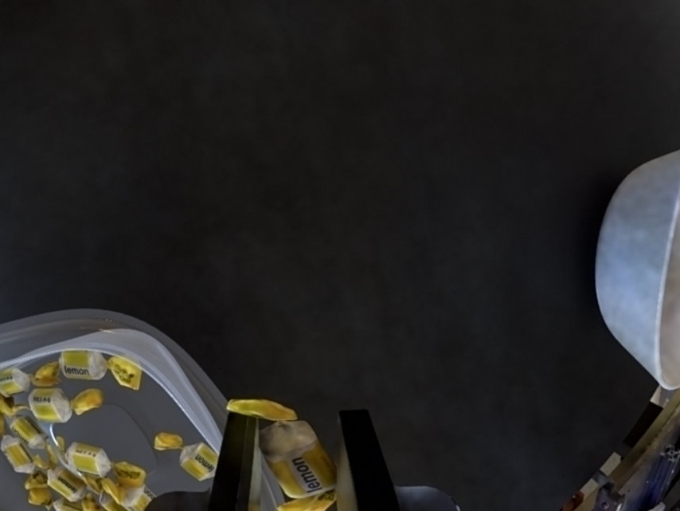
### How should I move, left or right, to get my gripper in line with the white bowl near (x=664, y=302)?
right

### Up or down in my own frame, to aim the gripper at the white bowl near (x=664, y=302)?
down

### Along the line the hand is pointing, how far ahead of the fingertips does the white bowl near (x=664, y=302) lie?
approximately 11.8 cm

